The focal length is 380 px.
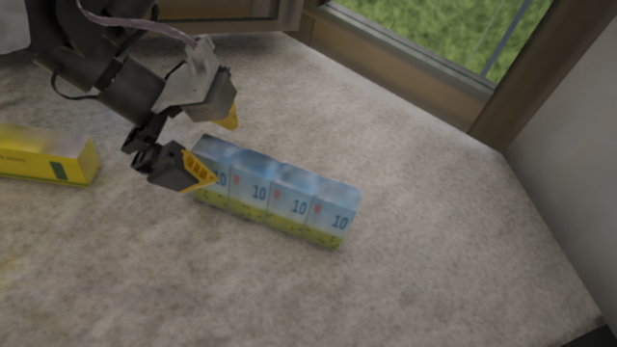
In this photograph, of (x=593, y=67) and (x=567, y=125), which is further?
(x=567, y=125)

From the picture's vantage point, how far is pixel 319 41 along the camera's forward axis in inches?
31.17

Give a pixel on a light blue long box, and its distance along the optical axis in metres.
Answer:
(292, 196), 0.440 metres

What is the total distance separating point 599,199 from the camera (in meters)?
0.516

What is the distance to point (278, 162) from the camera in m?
0.456

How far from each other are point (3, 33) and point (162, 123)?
144 mm

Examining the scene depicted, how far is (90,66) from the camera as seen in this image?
1.136ft

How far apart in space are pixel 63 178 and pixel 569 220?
2.274ft

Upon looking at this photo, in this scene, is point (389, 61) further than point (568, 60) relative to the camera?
Yes

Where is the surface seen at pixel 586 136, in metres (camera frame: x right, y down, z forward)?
(0.389, -0.052, 0.535)

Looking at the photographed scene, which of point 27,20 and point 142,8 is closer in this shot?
point 27,20

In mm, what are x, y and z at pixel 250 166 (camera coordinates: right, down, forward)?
(-67, -8, 442)

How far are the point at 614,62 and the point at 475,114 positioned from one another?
0.213 metres

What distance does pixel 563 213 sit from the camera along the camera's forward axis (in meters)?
0.568

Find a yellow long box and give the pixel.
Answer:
(54,164)

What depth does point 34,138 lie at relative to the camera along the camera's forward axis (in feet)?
1.490

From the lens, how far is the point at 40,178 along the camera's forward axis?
476 mm

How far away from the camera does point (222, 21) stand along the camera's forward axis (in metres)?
0.685

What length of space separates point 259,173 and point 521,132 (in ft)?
1.556
